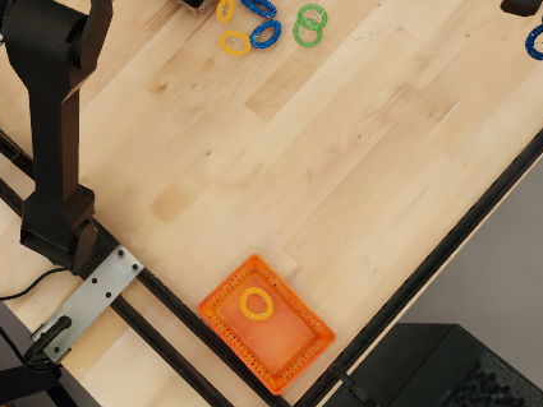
Tell me the distance from the viewpoint to the orange basket @ (266, 345). [millimeters] 798 mm
the depth at the blue coiled ring @ (537, 55), in millimeters? 796 mm
Identify the one closer to the camera: the spot at (442, 285) or the spot at (464, 331). The spot at (464, 331)
What's the depth of the spot at (216, 179) in this frame, in millimeters? 848 mm
Camera-to-spot at (191, 306) range, in millimeters? 808 mm
What's the spatial distance between the orange basket @ (266, 345) and the blue coiled ring @ (537, 55), in millimeters? 526 mm
Tell me the distance from the viewpoint to the spot at (330, 165). [millimeters] 856 mm
